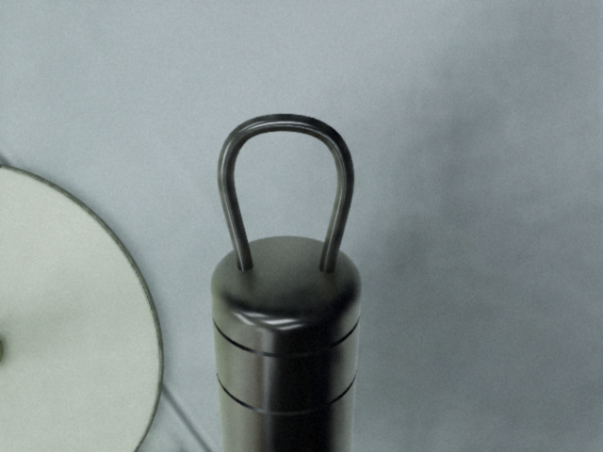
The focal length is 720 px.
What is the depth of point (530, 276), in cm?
24.9
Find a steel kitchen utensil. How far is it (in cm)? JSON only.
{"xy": [285, 381], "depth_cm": 6.9}
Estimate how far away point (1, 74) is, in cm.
26.0
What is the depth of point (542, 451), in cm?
26.1
